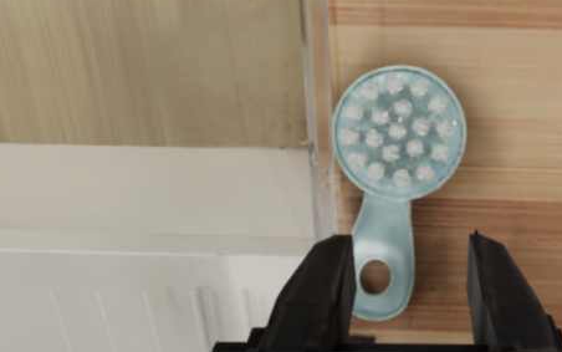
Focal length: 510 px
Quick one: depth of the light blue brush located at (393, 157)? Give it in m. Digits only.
0.139
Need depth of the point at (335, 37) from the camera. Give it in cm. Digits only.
15.7
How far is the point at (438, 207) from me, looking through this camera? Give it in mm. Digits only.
176
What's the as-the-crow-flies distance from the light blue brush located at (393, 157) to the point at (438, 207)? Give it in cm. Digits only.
4.7
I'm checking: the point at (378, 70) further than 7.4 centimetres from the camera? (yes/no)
Yes.
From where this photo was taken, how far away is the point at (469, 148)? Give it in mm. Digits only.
162
